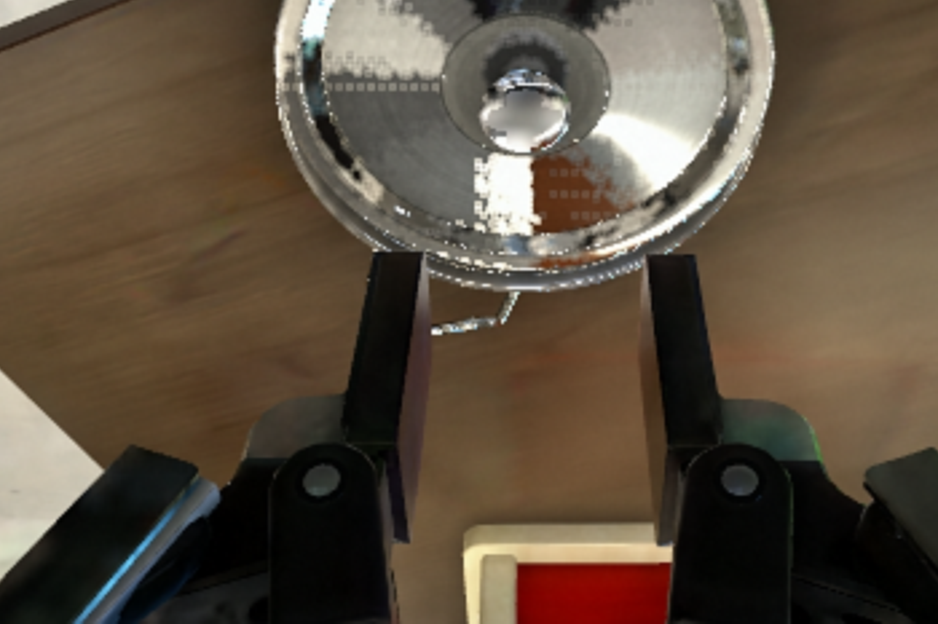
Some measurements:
How far left or right should I steer the arm to line up with point (339, 293) (millimeters)?
Left by 54 mm.
What advance is still needed to bring the fingertips level with point (885, 52) (millimeters)?
Approx. 95 mm.
Checking alignment with point (674, 132): does the arm go left or right?
Right.
